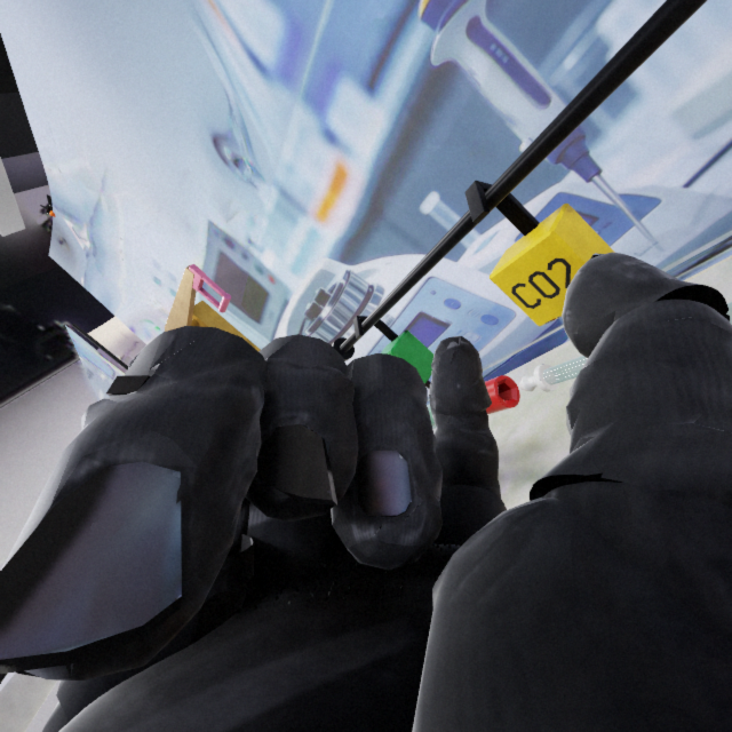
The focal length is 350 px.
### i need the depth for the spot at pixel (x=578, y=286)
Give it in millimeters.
The spot at pixel (x=578, y=286) sits about 76 mm away.

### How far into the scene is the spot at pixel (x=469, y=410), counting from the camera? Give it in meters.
Approximately 0.122 m.

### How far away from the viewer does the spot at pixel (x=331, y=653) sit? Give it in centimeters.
Its depth is about 4.4 cm.

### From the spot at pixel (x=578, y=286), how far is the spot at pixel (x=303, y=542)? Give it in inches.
The distance is about 3.1 in.

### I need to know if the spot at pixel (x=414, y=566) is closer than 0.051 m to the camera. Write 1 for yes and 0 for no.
0

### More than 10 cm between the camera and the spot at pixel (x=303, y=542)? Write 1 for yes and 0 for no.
0

